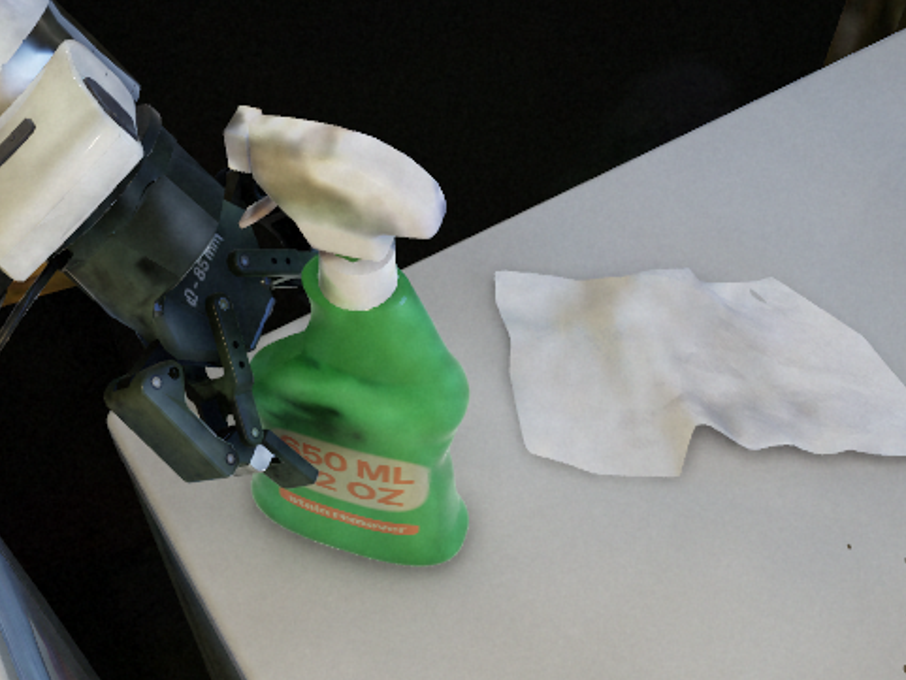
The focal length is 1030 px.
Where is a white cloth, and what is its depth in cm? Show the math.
Position in the image: (609, 402)
Edges: (510, 375), (889, 367)
Size in the image = √((889 - 510)² + (375 - 367)²) = 379 px
Real size ≈ 22.5 cm
Depth = focal length × real size / size in the image = 1030 × 22.5 / 379 = 61.1 cm
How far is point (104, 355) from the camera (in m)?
1.692
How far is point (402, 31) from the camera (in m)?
2.296
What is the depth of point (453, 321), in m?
0.650
